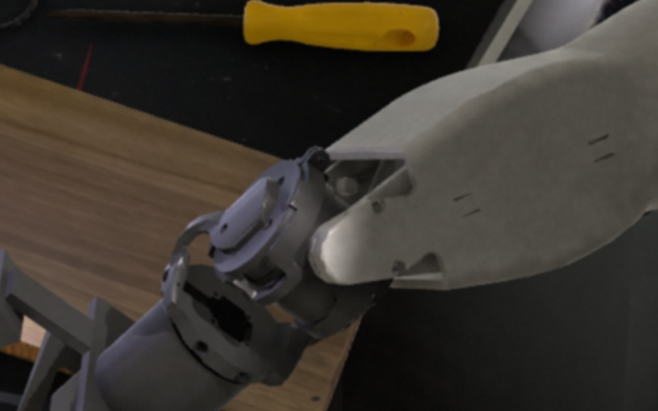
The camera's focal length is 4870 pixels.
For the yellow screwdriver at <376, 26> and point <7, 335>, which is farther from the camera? The yellow screwdriver at <376, 26>.
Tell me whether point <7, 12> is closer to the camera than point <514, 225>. No.
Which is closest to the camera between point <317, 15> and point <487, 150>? Point <487, 150>.
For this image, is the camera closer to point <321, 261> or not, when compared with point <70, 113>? Yes.
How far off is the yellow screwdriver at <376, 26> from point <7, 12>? 0.2 meters.
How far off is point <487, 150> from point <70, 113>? 0.4 meters.
